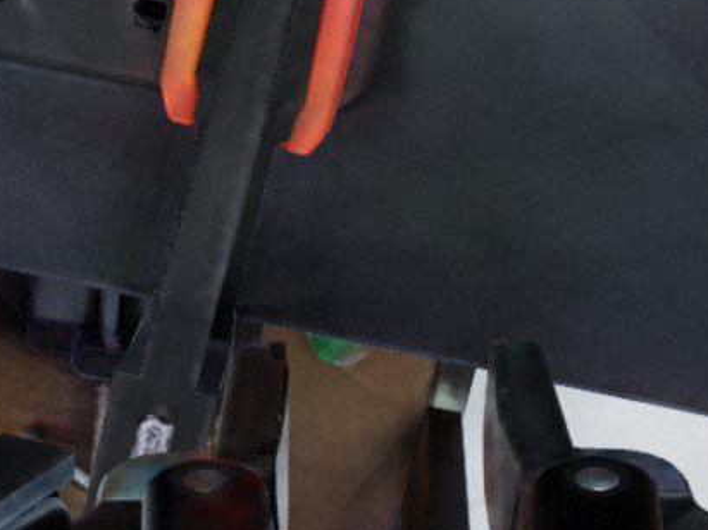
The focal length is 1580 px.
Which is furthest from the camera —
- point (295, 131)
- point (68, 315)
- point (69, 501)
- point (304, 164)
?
point (69, 501)

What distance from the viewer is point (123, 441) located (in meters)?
0.24

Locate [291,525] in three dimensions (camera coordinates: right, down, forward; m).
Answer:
(-0.042, 0.176, 1.061)

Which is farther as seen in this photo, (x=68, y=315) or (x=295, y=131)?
(x=68, y=315)

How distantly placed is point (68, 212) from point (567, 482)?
0.15m

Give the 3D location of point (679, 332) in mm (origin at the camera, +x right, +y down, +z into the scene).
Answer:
(58, 12, 280)

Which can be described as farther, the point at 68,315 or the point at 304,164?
the point at 68,315

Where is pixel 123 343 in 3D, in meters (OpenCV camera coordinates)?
(-0.141, 0.048, 0.966)

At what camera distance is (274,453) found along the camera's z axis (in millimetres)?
163

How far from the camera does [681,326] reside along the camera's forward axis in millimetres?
280

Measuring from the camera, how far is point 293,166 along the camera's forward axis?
27.2cm

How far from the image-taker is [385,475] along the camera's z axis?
104.7 centimetres

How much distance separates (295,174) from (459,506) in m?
0.65

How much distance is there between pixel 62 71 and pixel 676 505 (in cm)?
14.8

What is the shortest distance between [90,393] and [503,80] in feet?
2.62

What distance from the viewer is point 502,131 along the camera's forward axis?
0.27 m

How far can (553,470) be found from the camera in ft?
0.51

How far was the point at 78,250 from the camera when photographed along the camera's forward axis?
0.28 metres

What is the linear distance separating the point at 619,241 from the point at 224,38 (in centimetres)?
7.9

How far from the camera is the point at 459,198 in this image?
0.27 metres

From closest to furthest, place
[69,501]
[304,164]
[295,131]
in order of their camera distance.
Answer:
[295,131] → [304,164] → [69,501]

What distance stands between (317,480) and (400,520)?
0.206 ft

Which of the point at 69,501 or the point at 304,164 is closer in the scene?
the point at 304,164
